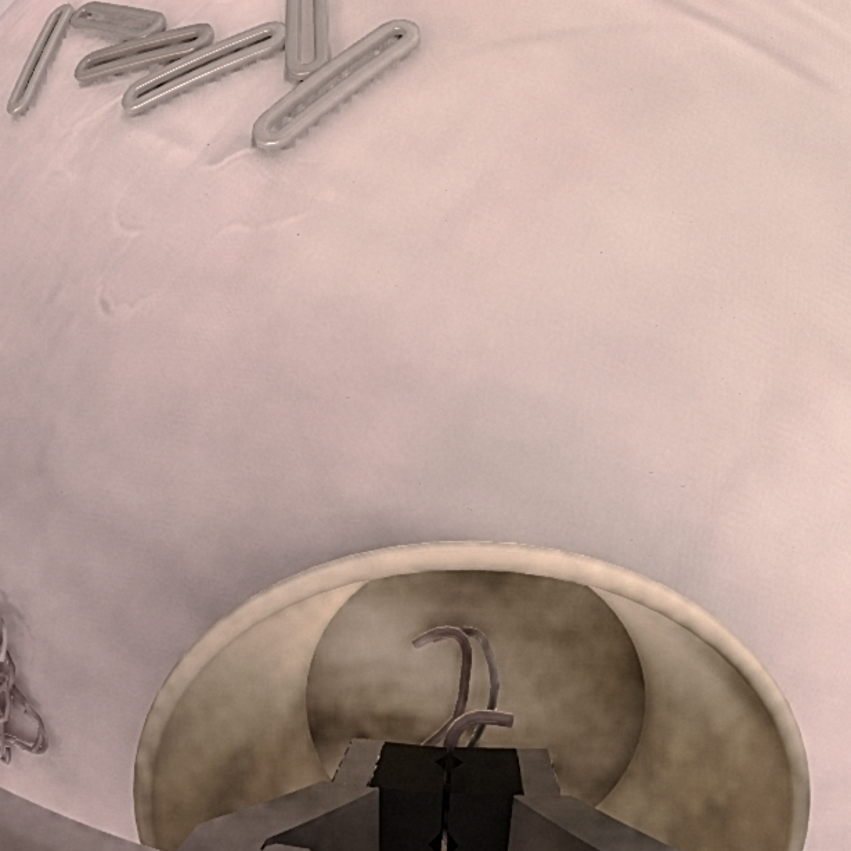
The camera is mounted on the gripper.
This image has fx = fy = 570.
Input: By how much should the gripper move forward to bring its tips level with the grey oval link at pixel (294,3)? Reply in plain English.
Output: Still 4.3 cm.
Input: To have my jaws aim straight at the grey oval link at pixel (294,3), which way in my camera view: up or down? Reply in plain English.
Output: It has to go up to point at the grey oval link at pixel (294,3).
Input: Sideways, where's the grey oval link at pixel (294,3) compared to the fingertips? Reply in plain English.
Output: Close to 5.3 cm to the left.
